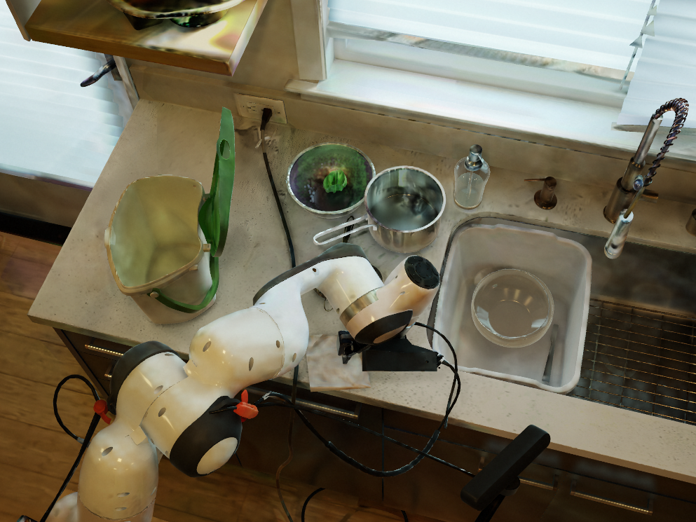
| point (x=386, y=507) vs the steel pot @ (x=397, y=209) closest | steel pot @ (x=397, y=209) |
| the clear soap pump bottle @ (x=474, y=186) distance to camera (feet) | 6.0 |
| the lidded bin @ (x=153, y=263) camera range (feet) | 6.1 |
